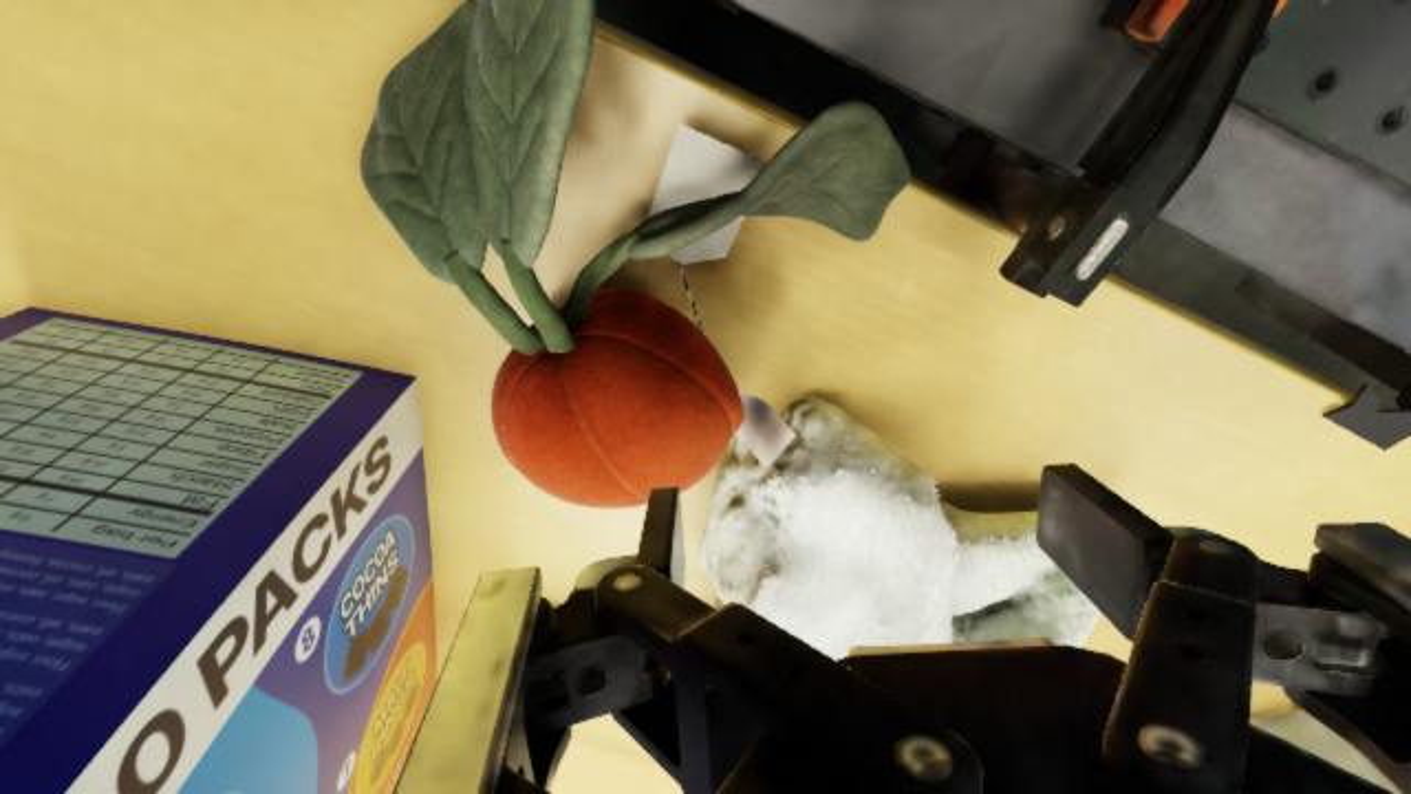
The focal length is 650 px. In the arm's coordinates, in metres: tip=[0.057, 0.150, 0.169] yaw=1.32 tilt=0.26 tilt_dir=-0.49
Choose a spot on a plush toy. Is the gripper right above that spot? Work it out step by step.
Plush toy: at (459, 135)
Spot straight below the gripper: (815, 330)
Error right in the picture ≈ -0.104 m
Error up in the picture ≈ 0.085 m
Picture right, in the arm's axes = (cos(yaw), sin(yaw)) = (cos(1.32), sin(1.32)) = (0.248, 0.969)
Picture up, in the arm's axes = (-sin(yaw), cos(yaw)) = (-0.969, 0.248)
Move = error right * picture right + error up * picture up = -0.104 * (0.248, 0.969) + 0.085 * (-0.969, 0.248) = (-0.108, -0.080) m
Goal = tip + move = (0.057, 0.150) + (-0.108, -0.080) = (-0.051, 0.070) m
Length of the move = sqrt((-0.108)^2 + (-0.080)^2) = 0.134 m
Lined up (within 0.02 m)? 0.134 >= 0.02, so no
